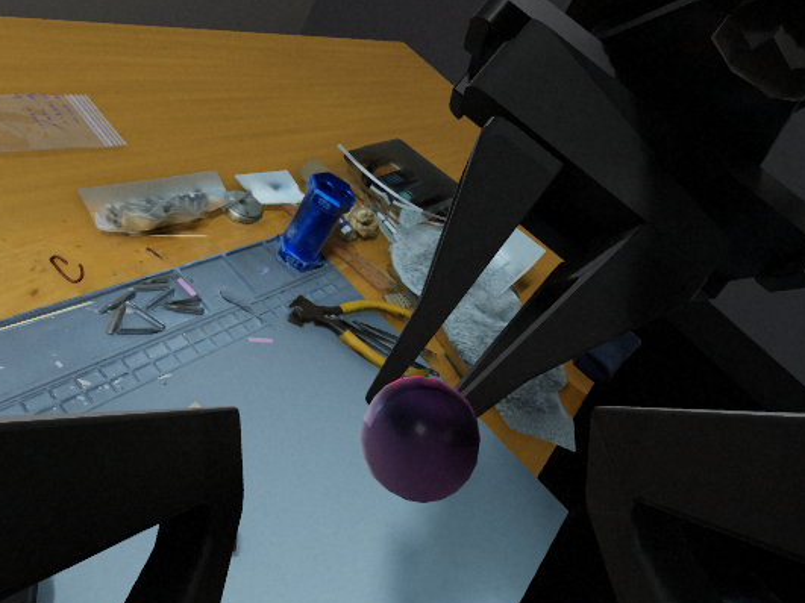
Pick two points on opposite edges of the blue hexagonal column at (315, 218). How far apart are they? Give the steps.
Physical size ≈ 8.6 cm
Edges: (288, 266), (339, 177)
Size in the image = √((339 − 288)² + (266 − 177)²) = 103 px
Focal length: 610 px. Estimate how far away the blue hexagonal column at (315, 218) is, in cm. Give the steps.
Distance from the camera = focal length × physical size ÷ size in the image = 610 × 8.6 ÷ 103 = 50.9 cm
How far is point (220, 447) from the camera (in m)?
0.071
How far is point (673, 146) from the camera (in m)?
0.141
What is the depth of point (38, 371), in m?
0.342
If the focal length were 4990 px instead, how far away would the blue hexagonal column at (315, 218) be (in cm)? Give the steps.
Distance from the camera = focal length × physical size ÷ size in the image = 4990 × 8.6 ÷ 103 = 416.6 cm
